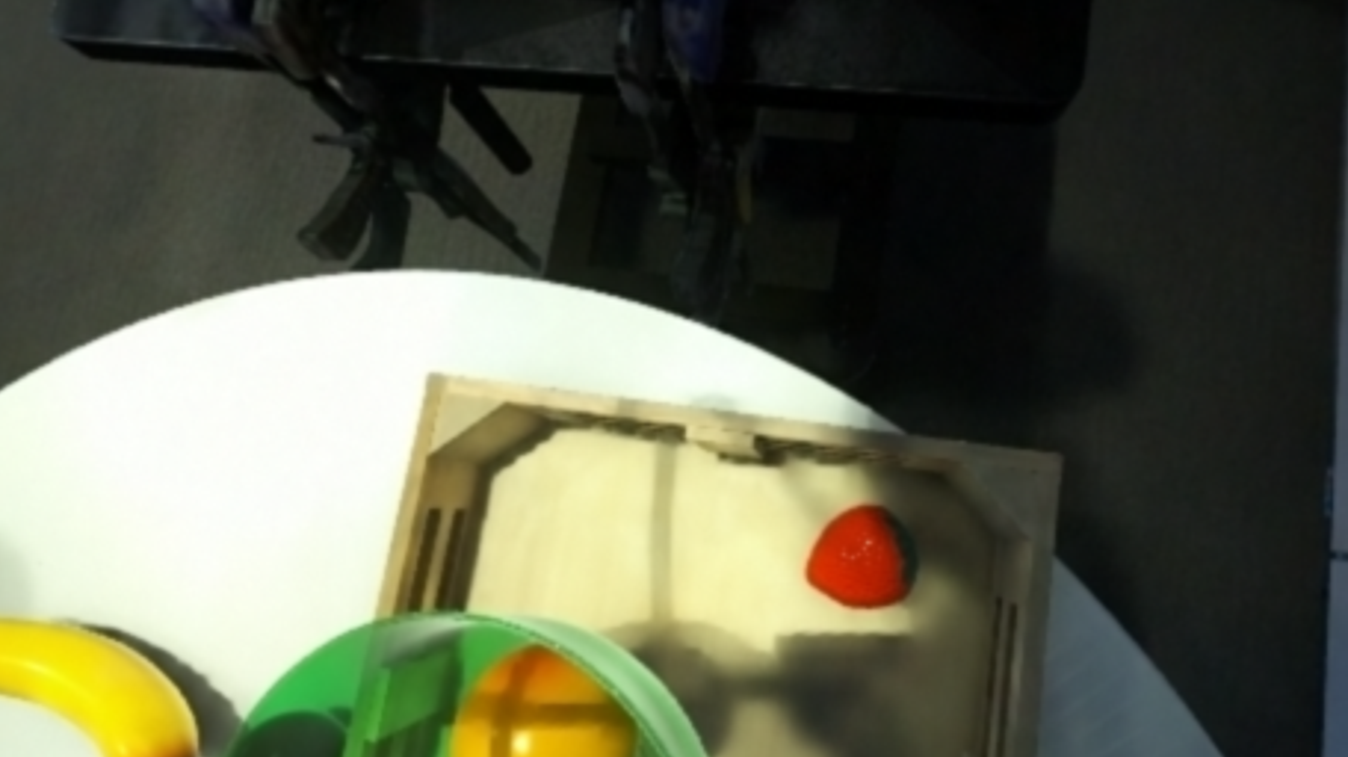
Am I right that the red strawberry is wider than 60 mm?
No
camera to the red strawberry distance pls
Roughly 255 mm
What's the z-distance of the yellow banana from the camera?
Roughly 306 mm
